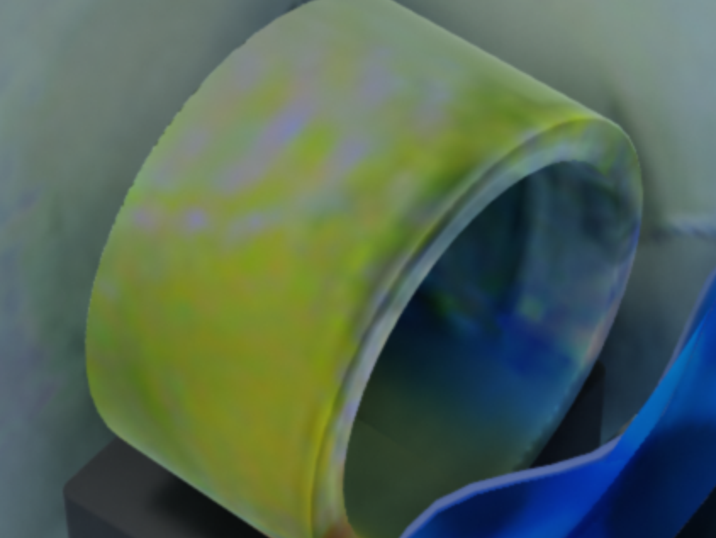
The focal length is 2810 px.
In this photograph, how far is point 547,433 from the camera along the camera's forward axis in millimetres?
480

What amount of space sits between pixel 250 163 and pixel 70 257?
0.239 feet

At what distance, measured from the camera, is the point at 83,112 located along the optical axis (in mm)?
469

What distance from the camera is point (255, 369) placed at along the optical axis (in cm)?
41.8

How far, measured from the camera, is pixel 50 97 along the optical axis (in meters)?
0.458

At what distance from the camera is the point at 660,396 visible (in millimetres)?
452

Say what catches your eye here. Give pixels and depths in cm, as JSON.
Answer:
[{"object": "yellow green tape roll", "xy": [316, 316], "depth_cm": 41.2}]

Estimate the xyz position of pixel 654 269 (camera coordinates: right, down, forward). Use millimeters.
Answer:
(52, 0, 496)

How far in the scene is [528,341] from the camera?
0.480 metres

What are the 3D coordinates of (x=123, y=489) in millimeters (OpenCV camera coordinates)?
(-40, 37, 482)

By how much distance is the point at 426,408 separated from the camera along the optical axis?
0.483 metres

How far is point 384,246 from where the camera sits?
41.0cm

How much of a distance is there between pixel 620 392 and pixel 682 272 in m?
0.040
